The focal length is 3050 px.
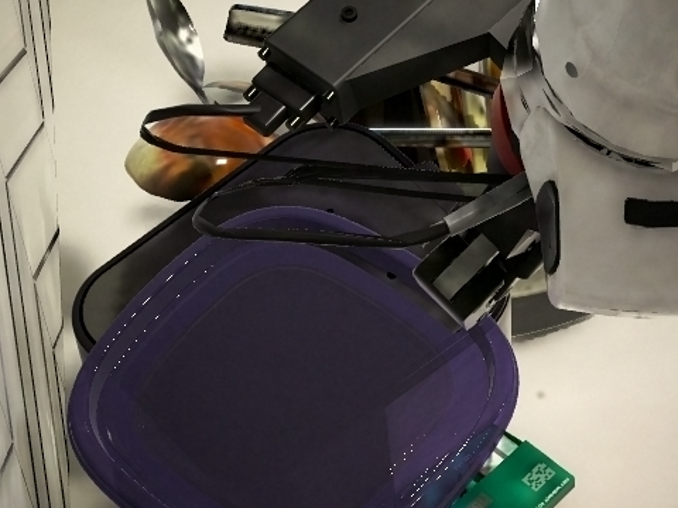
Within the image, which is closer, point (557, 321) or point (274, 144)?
point (274, 144)

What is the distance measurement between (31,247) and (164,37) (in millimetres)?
138

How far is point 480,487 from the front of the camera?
1.50 meters

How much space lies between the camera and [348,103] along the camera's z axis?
1.07m

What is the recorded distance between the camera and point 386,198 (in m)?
1.36

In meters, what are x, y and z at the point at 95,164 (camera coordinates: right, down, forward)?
(-0.136, -0.050, 1.697)

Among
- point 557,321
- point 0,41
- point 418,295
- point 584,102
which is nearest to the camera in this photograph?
point 584,102

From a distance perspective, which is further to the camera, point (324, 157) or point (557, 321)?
point (557, 321)

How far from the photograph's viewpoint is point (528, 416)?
5.189 feet

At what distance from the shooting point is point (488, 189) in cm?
116.2

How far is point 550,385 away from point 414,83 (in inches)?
20.89

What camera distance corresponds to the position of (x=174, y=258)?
134.6 cm

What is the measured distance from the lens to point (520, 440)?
151.5cm

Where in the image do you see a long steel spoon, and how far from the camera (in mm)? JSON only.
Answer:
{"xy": [170, 31], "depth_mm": 1482}

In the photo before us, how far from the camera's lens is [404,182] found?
1.36 meters

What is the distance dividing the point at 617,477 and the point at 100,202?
33.3cm

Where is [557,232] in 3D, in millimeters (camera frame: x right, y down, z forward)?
(74, -7, 1036)

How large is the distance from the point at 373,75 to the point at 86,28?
707 mm
